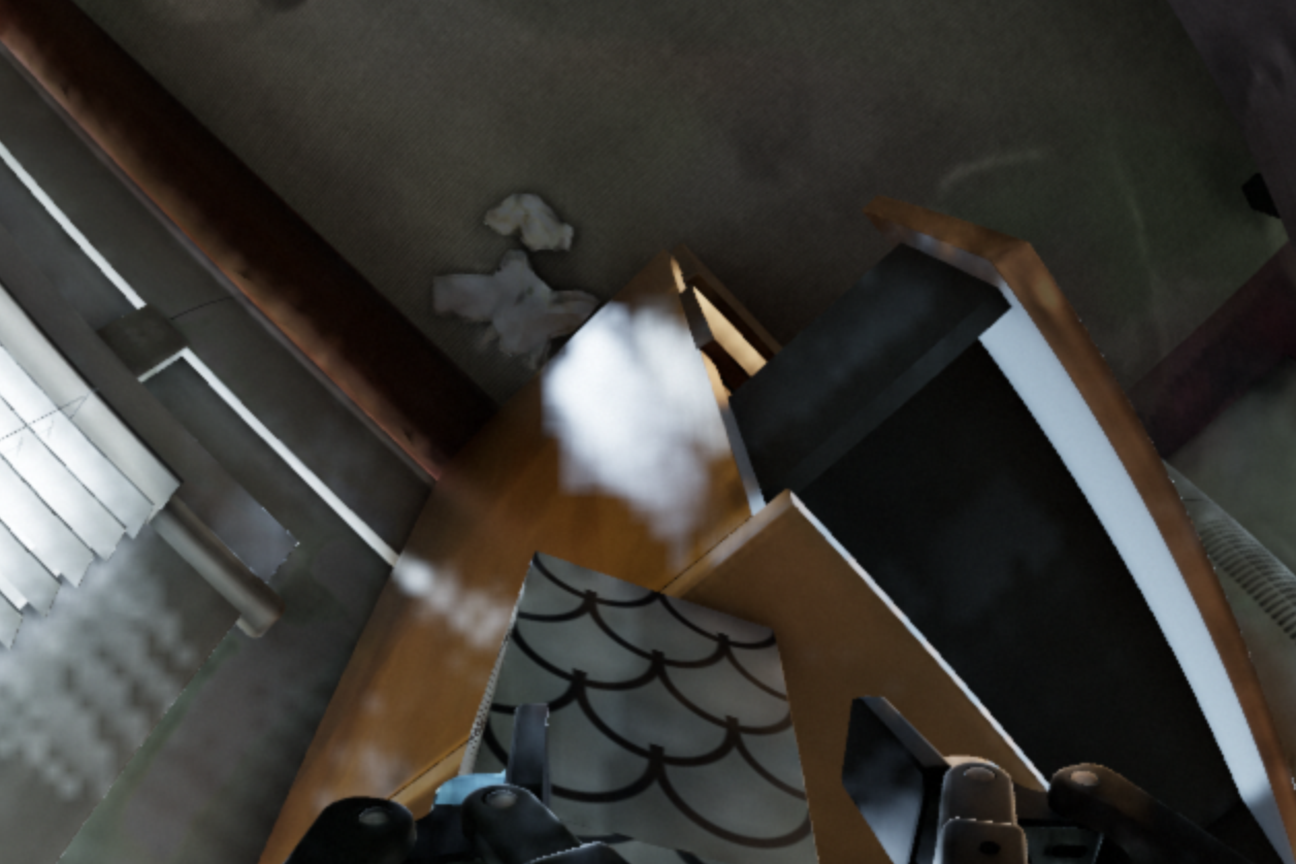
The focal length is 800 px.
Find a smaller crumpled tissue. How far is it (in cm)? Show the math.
Location: (539, 223)
Endpoints: (497, 204), (571, 241)
Size in the image = sqrt((571 - 497)^2 + (241 - 204)^2) = 83 px
True size: about 10.9 cm
Distance = focal length * true size / size in the image = 800 * 10.9 / 83 = 105.1 cm
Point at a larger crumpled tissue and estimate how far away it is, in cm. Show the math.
Location: (519, 304)
Endpoints: (484, 344), (530, 266)
Size in the image = sqrt((530 - 484)^2 + (344 - 266)^2) = 91 px
True size: about 12.2 cm
Distance = focal length * true size / size in the image = 800 * 12.2 / 91 = 107.3 cm
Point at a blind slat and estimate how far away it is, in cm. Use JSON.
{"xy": [19, 493], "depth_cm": 49.1}
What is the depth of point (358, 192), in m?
1.019
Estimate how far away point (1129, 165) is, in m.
0.892
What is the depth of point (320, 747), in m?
0.613
